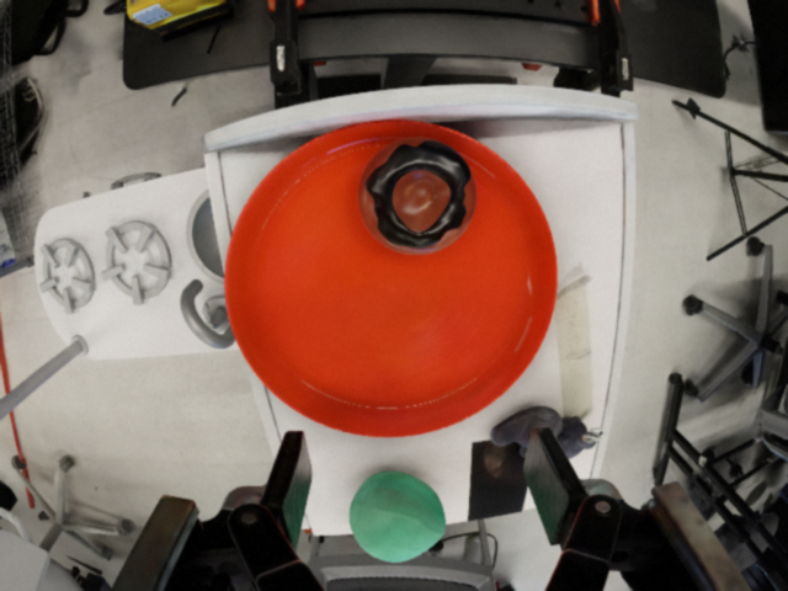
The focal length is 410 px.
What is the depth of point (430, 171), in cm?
18.4
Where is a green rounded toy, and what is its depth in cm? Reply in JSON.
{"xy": [410, 511], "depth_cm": 23.5}
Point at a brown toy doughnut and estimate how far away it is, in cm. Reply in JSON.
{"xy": [427, 208], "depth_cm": 19.4}
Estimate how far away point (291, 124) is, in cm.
16.6
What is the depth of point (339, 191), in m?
0.212
